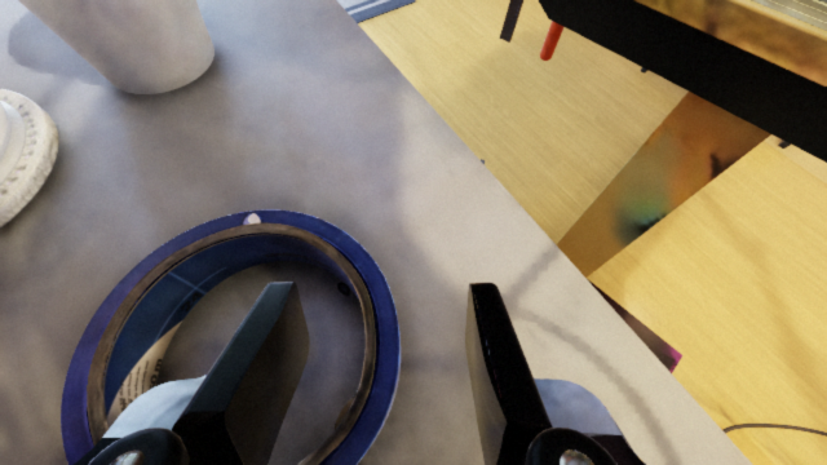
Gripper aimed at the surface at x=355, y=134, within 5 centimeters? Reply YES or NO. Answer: YES
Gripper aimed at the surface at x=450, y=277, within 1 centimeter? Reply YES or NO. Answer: NO
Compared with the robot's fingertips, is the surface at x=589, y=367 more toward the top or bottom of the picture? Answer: Bottom
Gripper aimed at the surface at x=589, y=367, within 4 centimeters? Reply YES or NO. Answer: NO
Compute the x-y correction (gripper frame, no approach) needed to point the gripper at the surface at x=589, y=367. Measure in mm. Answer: Right: 72 millimeters; down: 42 millimeters
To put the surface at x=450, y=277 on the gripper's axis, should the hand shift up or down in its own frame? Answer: Down
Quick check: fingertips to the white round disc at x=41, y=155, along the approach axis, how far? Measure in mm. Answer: Approx. 80 millimeters
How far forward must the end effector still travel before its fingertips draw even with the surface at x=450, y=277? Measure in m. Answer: Approx. 0.044 meters
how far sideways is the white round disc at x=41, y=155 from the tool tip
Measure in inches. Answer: Left: 6.2 inches
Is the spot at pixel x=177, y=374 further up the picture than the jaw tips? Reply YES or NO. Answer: NO
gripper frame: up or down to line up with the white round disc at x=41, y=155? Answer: Up
